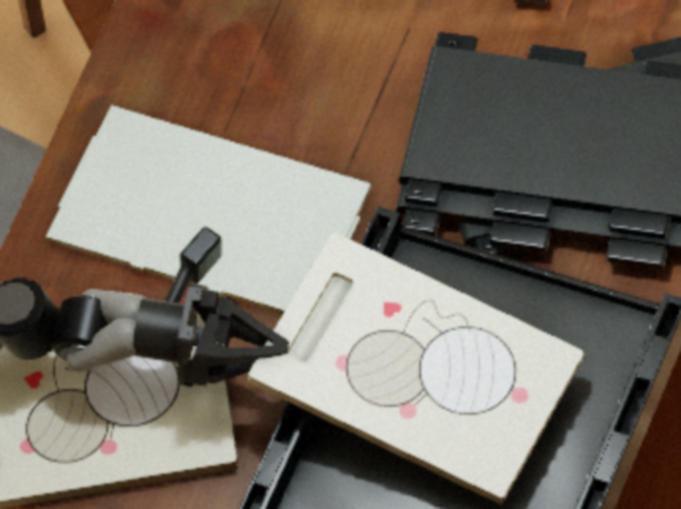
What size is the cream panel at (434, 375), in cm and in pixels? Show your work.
Real size ≈ 27.3 cm
Endpoints: (289, 305), (542, 428)
Size in pixels = sqrt((542 - 289)^2 + (428 - 305)^2) = 281 px
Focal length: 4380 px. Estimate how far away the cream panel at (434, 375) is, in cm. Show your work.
Distance = focal length * real size / size in pixels = 4380 * 27.3 / 281 = 425.5 cm
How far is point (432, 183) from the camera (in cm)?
434.4
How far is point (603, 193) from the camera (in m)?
4.323
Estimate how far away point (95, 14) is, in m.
4.869
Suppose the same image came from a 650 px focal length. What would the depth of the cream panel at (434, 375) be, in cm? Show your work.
Distance = focal length * real size / size in pixels = 650 * 27.3 / 281 = 63.1 cm
